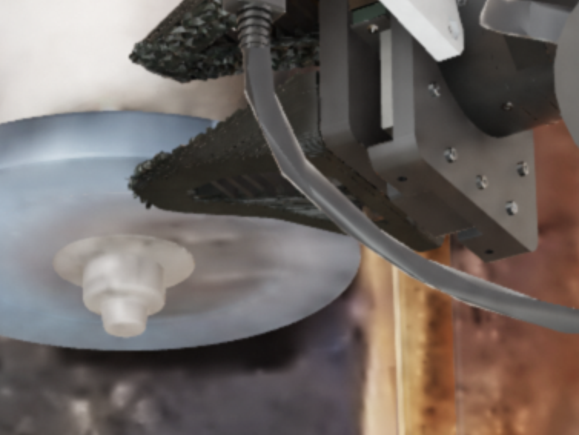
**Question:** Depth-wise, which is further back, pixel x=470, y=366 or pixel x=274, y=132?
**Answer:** pixel x=470, y=366

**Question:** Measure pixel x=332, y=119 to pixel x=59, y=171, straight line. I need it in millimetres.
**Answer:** 116 millimeters

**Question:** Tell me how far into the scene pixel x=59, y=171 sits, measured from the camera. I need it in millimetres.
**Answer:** 760 millimeters

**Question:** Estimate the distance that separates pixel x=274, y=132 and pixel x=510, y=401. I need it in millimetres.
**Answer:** 158 millimeters

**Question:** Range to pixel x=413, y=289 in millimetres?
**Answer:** 769 millimeters

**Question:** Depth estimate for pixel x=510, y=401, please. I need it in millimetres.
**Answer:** 752 millimeters

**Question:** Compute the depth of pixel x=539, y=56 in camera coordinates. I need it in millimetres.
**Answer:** 666 millimeters

